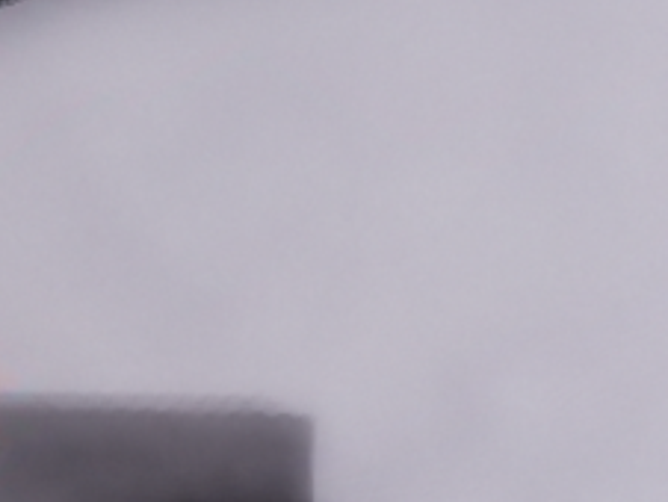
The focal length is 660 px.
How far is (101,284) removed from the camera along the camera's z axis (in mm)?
102

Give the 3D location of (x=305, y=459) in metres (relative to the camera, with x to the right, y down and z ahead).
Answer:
(-0.004, 0.036, 0.110)

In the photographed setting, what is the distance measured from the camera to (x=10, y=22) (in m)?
0.093

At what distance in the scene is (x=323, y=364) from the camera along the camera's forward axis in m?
0.108

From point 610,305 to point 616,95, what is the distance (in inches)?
1.45

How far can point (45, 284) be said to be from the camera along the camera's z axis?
0.100 metres

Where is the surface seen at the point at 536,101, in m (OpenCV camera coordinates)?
(0.034, -0.025, 0.106)

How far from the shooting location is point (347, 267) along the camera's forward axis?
106 mm

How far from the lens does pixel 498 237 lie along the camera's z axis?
0.109 metres

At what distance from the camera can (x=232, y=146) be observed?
0.332 ft

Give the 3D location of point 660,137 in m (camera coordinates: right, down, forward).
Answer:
(0.060, -0.021, 0.111)

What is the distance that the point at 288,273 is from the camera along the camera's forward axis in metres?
0.105

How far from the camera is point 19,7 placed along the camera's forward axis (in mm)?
93
